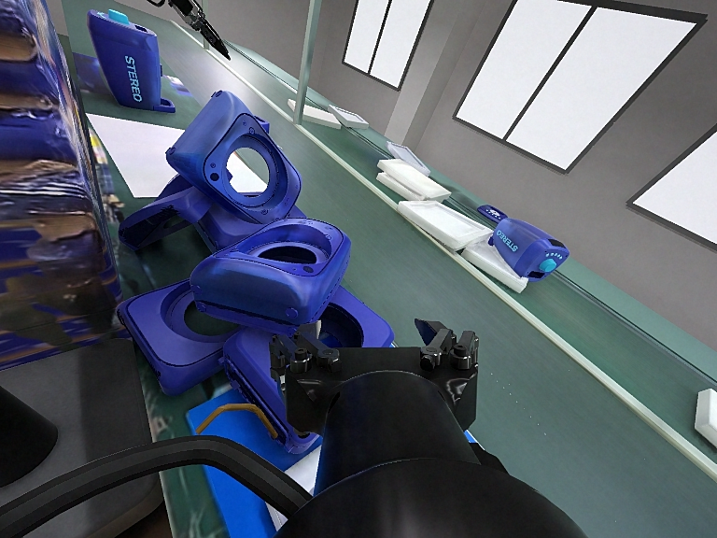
Is the gripper pointing at the blue plastic housing seen at (291, 292) tightly enough, meaning within 4 centimetres? Reply YES or NO.
NO.
Aligning with the point at (255, 375). Lateral correction? Vertical correction? No need to be exact. Say it as you would aloud.
Left thirteen centimetres, down eight centimetres.
Give me the fingertip distance to the point at (398, 339). No need to be exact. Say it as you would aloud.
Thirty-four centimetres.
How far laterally do the gripper fingers have to travel to be aligned with the point at (227, 185)? No need to be exact. Say it as you would aloud.
Left twenty-five centimetres.
How deep is the blue plastic housing seen at (291, 292) relative to the fingertips, in the gripper's pointing direction? No need to be exact. Say it as you would aloud.
Five centimetres.
